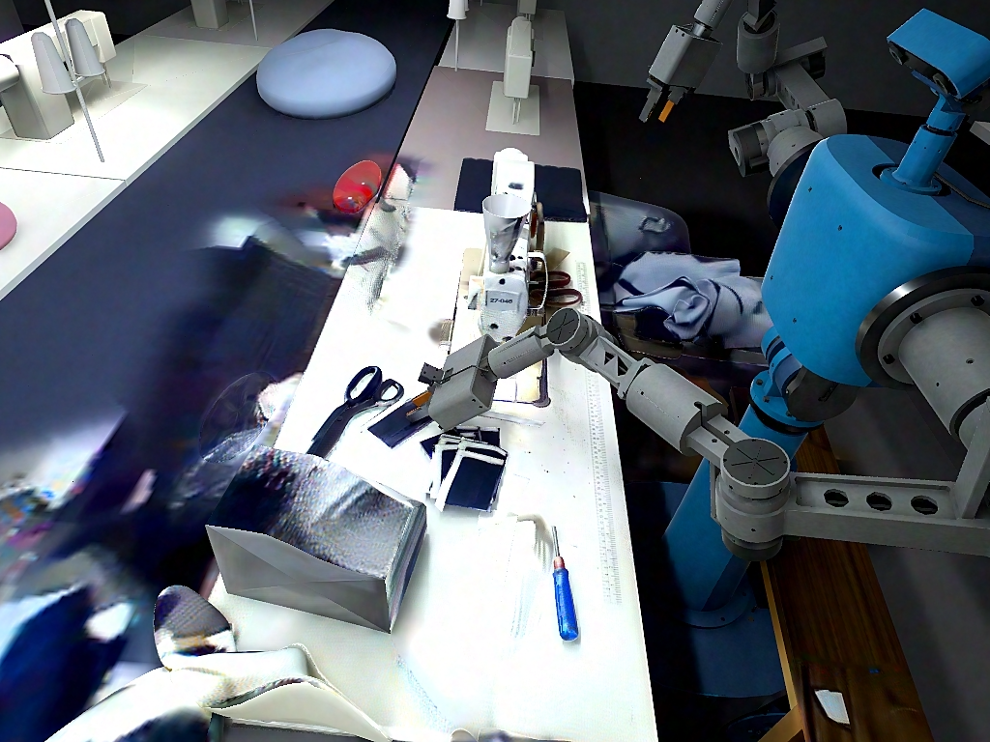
nearest to cam (the sewing machine @ (x=509, y=248)|the box @ (x=285, y=529))	box
the box @ (x=285, y=529) - width (centimetres)	23.9
the white cloth @ (x=302, y=688) z distance from camera (centimetres)	61.6
